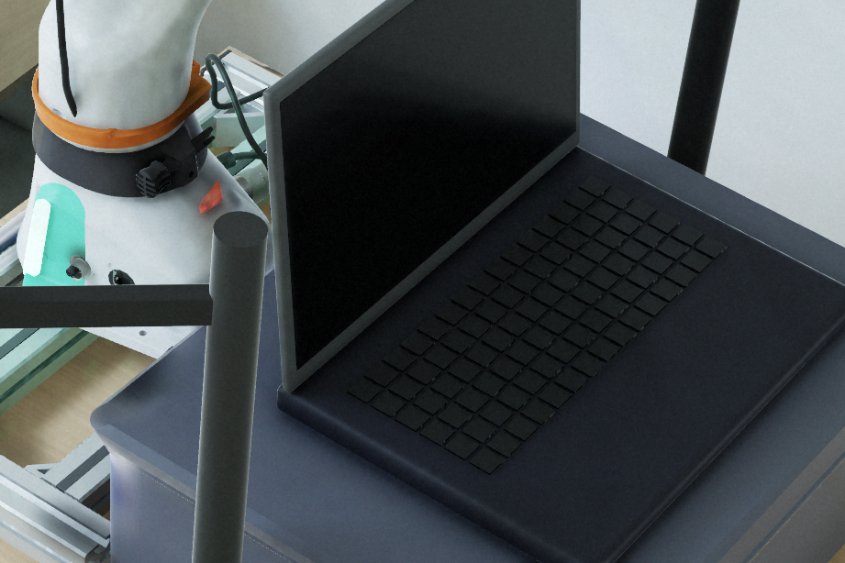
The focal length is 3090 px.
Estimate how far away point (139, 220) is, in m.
2.263
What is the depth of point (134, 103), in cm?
221.8
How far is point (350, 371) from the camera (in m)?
2.069
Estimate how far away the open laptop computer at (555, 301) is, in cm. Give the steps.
Physical size: about 37.5 cm
Endpoints: (348, 27), (691, 482)
Size in pixels = sqrt((691 - 348)^2 + (482 - 27)^2) = 570 px
Distance = focal length * physical size / size in pixels = 3090 * 37.5 / 570 = 203.3 cm
